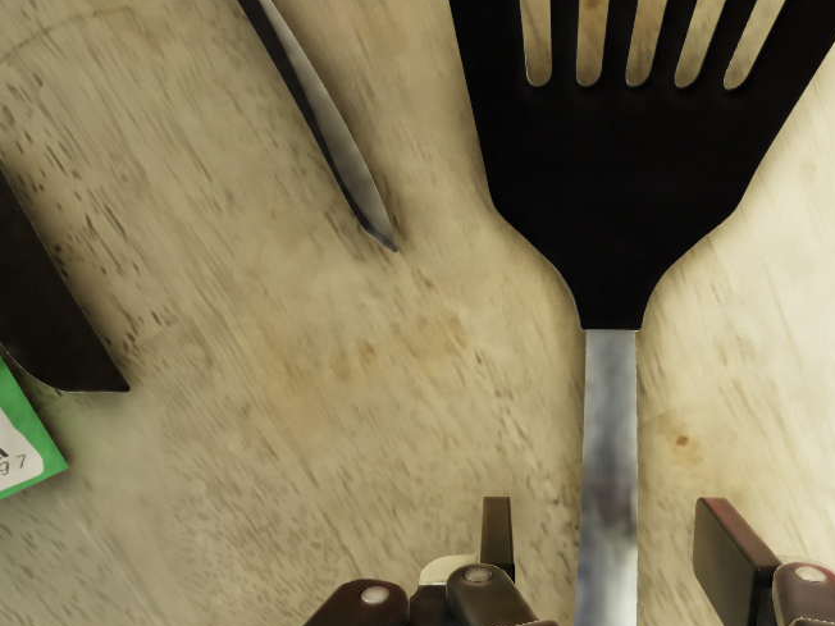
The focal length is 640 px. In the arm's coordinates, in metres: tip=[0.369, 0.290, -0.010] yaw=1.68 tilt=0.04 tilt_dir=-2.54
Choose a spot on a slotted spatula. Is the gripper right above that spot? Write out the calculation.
Slotted spatula: pixel (664, 149)
Where the gripper would land: (589, 506)
Gap right in the picture ≈ 0.012 m
Gap up in the picture ≈ 0.094 m
Picture right, in the arm's axes = (cos(yaw), sin(yaw)) = (cos(1.68), sin(1.68)) = (-0.109, 0.994)
Picture up, in the arm's axes = (-sin(yaw), cos(yaw)) = (-0.994, -0.109)
Move = gap right * picture right + gap up * picture up = 0.012 * (-0.109, 0.994) + 0.094 * (-0.994, -0.109) = (-0.095, 0.002) m
Target = tip + move = (0.369, 0.290) + (-0.095, 0.002) = (0.274, 0.292) m
Length of the move = sqrt((-0.095)^2 + 0.002^2) = 0.095 m
Lined up (within 0.02 m)? 0.095 >= 0.02, so no
